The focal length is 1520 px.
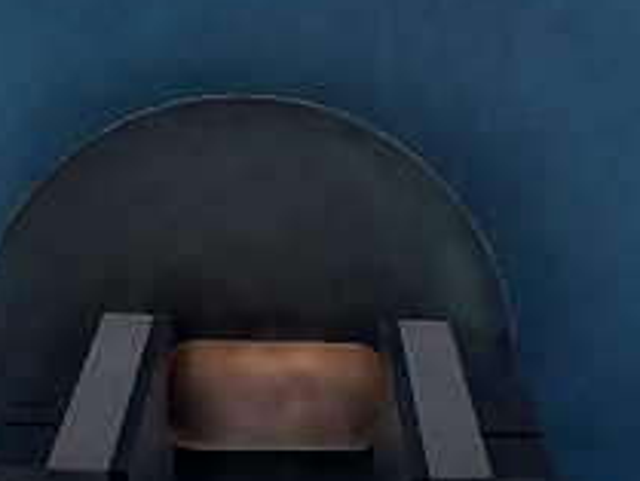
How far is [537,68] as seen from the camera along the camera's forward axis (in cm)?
18.9

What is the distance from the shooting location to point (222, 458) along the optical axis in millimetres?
164

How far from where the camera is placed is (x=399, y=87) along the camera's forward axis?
7.44 inches

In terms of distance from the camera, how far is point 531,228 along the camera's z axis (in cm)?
19.2

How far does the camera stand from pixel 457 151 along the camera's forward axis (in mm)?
190

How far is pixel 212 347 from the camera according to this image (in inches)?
5.97

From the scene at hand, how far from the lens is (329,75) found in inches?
7.43

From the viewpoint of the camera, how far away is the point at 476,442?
127mm

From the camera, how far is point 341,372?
0.149 m
